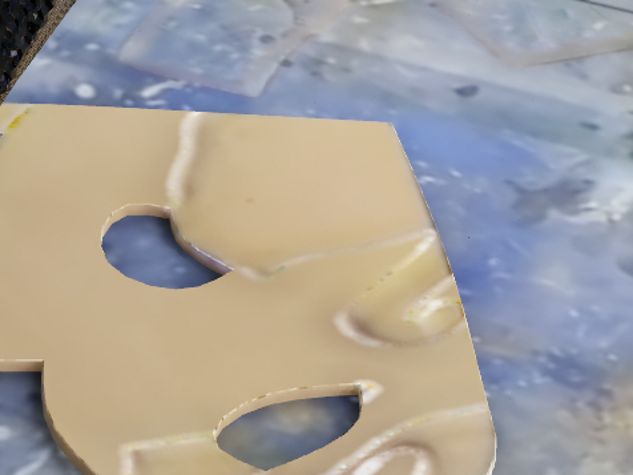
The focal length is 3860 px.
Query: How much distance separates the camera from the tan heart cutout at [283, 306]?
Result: Its depth is about 888 millimetres.
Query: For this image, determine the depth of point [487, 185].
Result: 945 millimetres.
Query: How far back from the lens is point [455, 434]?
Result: Point [455, 434] sits about 858 millimetres away.
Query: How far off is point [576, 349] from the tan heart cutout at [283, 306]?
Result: Around 69 millimetres.
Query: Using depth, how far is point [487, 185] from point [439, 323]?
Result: Estimated: 65 millimetres.
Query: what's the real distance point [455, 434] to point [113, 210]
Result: 107 millimetres or so.
